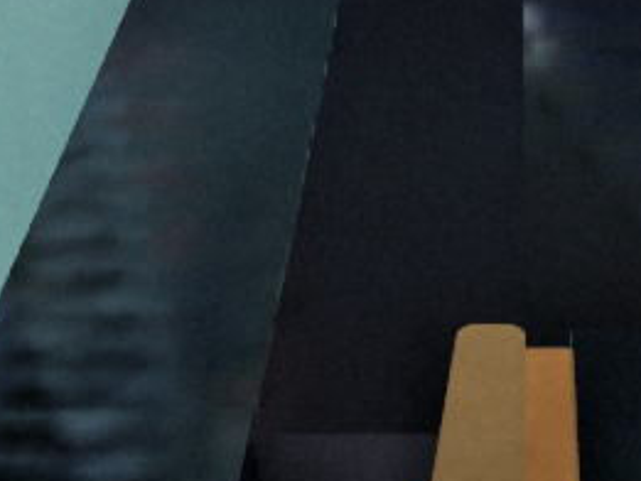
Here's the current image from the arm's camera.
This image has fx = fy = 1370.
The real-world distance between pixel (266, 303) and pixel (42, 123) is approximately 10.6 cm.
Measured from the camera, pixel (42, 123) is 20.9 cm away.
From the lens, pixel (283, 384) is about 10.7 cm away.
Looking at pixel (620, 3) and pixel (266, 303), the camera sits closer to pixel (266, 303).
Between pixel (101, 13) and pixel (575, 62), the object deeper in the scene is pixel (101, 13).
